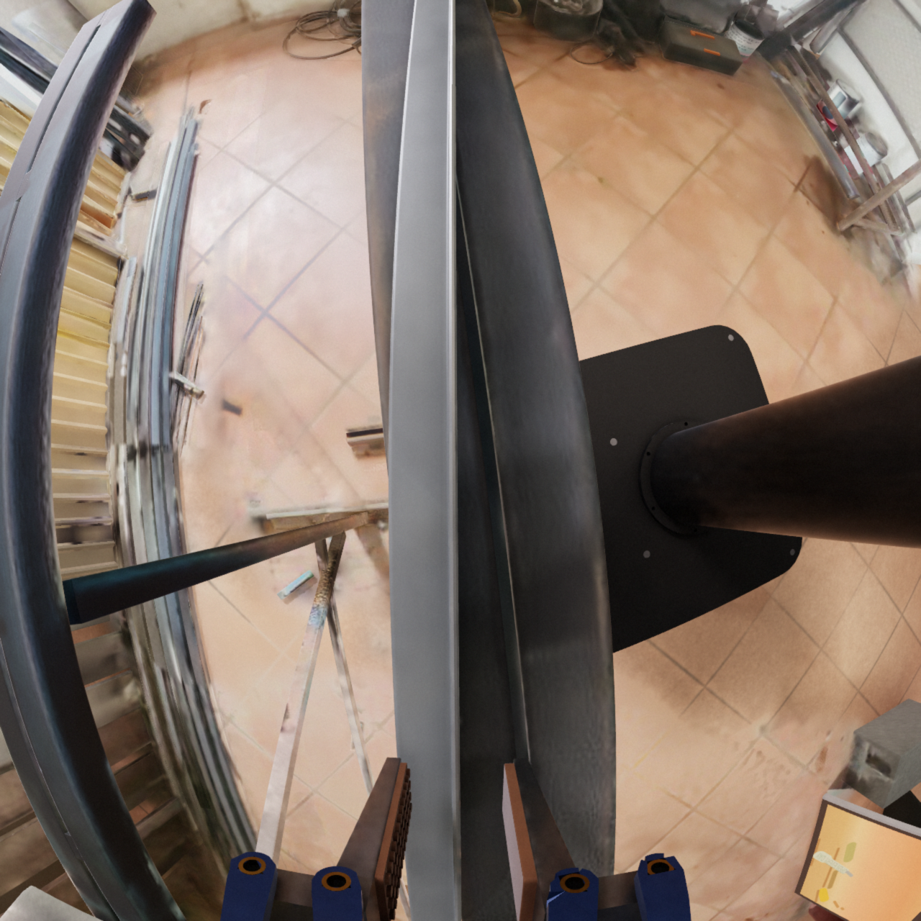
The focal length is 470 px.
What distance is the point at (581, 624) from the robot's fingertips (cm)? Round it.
7 centimetres.
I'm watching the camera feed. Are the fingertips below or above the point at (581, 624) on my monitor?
Below.
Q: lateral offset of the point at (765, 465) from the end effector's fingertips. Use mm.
Right: 309 millimetres.
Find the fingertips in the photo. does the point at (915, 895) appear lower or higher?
Lower.
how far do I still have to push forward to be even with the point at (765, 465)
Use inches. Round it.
11 inches.
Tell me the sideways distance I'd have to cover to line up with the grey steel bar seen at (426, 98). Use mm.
Left: 13 millimetres.
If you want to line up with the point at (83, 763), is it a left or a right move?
Left.
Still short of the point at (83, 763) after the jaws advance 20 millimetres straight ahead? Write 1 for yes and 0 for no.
1
